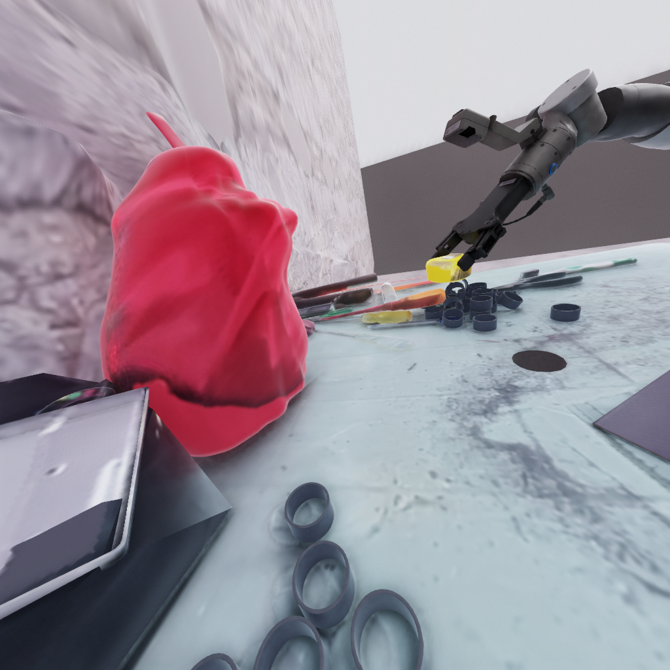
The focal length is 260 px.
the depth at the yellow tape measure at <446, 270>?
Approximately 37.9 cm.

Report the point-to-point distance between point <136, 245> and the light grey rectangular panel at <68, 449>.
About 14.6 cm, straight-line.

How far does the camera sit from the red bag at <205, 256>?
About 19.0 cm from the camera.

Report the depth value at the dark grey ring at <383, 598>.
12.0 cm or so.

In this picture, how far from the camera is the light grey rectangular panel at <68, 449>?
The light grey rectangular panel at <68, 449> sits about 13.2 cm away.

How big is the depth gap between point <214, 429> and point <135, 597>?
Looks like 9.0 cm.

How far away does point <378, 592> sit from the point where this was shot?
Somewhere near 11.9 cm.

